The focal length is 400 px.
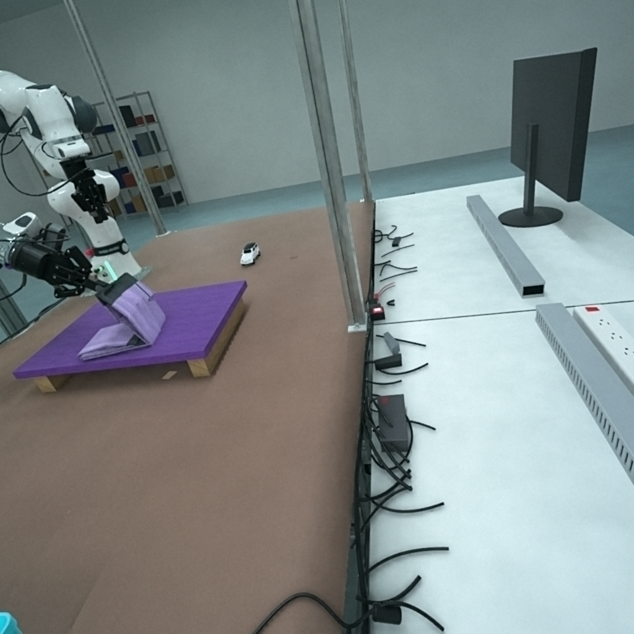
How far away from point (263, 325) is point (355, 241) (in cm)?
61.0

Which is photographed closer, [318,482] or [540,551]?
[540,551]

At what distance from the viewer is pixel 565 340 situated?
0.736 meters

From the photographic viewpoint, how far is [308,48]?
2.348ft

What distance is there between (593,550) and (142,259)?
1905mm

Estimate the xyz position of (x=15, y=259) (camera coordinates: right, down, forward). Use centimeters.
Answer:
(-64.0, -12.1, 85.5)

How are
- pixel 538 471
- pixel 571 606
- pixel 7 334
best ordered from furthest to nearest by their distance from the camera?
1. pixel 7 334
2. pixel 538 471
3. pixel 571 606

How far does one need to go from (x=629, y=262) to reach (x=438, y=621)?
978 millimetres

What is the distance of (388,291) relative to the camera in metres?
1.128

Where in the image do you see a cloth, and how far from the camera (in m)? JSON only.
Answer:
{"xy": [119, 295], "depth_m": 0.938}

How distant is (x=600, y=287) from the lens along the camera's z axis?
0.935m

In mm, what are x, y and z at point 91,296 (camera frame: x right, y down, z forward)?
(-879, -81, 1575)

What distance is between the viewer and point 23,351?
1246 mm

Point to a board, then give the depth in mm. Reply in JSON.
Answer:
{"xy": [190, 325], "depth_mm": 984}

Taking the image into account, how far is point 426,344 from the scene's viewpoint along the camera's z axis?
2.884 feet

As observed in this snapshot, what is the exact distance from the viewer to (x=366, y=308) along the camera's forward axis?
1050 mm

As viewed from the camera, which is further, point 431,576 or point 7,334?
point 7,334

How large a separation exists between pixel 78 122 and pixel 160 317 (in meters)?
0.639

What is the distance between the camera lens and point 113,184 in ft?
4.987
